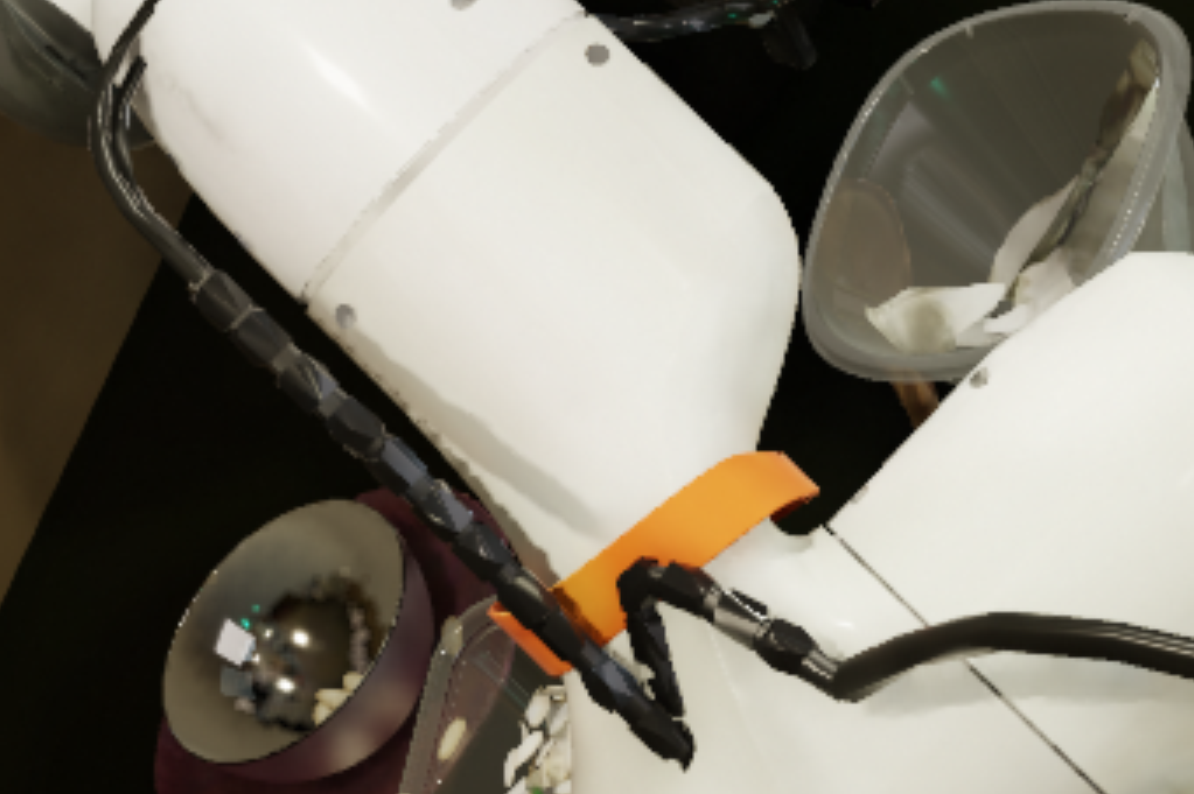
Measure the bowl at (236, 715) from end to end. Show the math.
Actual size ≈ 12.5 cm
Edges: (241, 775), (374, 509)
Apparent size = √((374 − 241)² + (775 − 509)²) = 297 px
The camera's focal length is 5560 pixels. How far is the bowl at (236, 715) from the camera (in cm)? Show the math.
Depth = focal length × actual size / apparent size = 5560 × 12.5 / 297 = 234.0 cm
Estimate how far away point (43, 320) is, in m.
2.513
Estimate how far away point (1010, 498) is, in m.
1.420
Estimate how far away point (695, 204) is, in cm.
143.9
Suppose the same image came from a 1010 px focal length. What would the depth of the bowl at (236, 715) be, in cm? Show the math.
Depth = focal length × actual size / apparent size = 1010 × 12.5 / 297 = 42.5 cm
